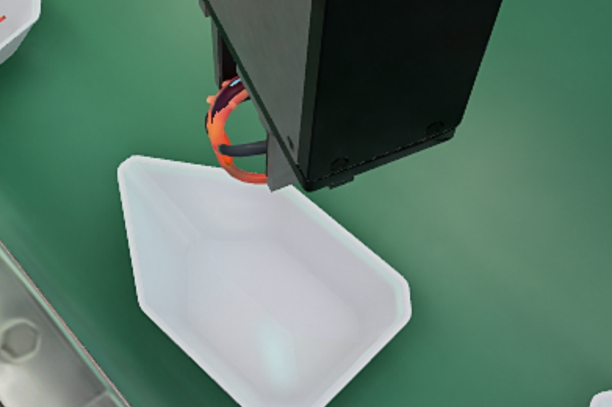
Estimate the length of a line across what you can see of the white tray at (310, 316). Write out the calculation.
Real span ≈ 13.2 cm
Edge pixels: (129, 156), (355, 373)
Apparent span = √((355 − 129)² + (373 − 156)²) = 313 px
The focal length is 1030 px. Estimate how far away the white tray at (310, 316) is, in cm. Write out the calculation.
Depth = focal length × real span ÷ apparent span = 1030 × 13.2 ÷ 313 = 43.4 cm
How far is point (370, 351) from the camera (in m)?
0.395
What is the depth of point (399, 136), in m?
0.257
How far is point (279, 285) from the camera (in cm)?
43.6
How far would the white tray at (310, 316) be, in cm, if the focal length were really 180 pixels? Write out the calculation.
Depth = focal length × real span ÷ apparent span = 180 × 13.2 ÷ 313 = 7.6 cm
